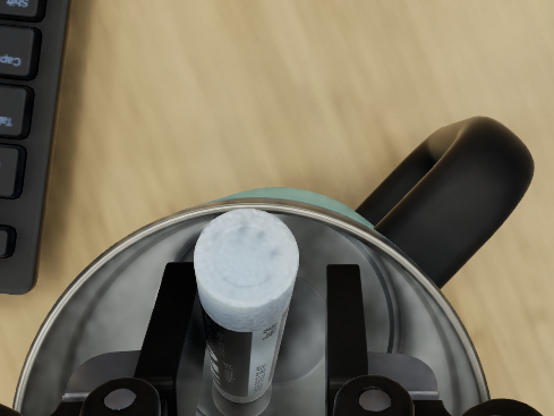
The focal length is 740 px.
how far do my fingers have to go to hit the spot at pixel x=322, y=117, each way
Use a full sentence.
Answer:
Travel 14 millimeters to the right, 4 millimeters up and 99 millimeters forward.
Give the vertical distance between the gripper's pointing direction and the spot at pixel x=241, y=61 in the hand-mounted camera view. Tell me briefly.
Answer:
21 millimeters up relative to the gripper axis.
The spot at pixel x=9, y=33 - up or down from the gripper's centerline in the wrist image? Tell me briefly.
Answer:
The answer is up.
Would you need to slide right to line up with the spot at pixel x=9, y=33? True or false?
Answer:
false
How much does the wrist need to advance for the fingertips to be even with the spot at pixel x=241, y=61? Tell me briefly.
Answer:
Looks like 108 millimeters.
Is the spot at pixel x=241, y=61 leftwards compared to the claw? True or false?
Answer:
true
How far ahead of the fingertips is the spot at pixel x=9, y=33, measured along the gripper's pointing direction? Tell me briefly.
Answer:
88 millimeters more.
